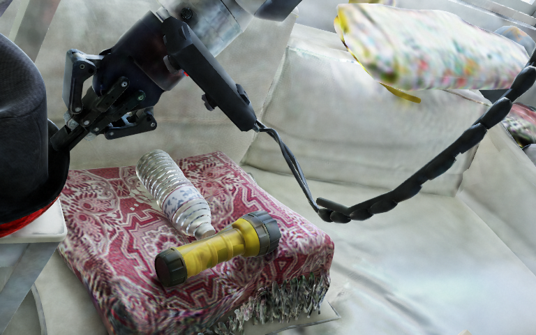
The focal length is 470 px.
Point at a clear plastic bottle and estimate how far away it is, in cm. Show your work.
Pixel: (179, 211)
Edges: (157, 204), (188, 180)
Span in pixels = sqrt((188 - 157)**2 + (204 - 180)**2) = 39 px
True span ~ 6.7 cm
Depth = focal length * true span / span in pixels = 470 * 6.7 / 39 = 80.7 cm
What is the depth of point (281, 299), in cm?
80.3
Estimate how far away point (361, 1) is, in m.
1.186
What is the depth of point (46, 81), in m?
0.764
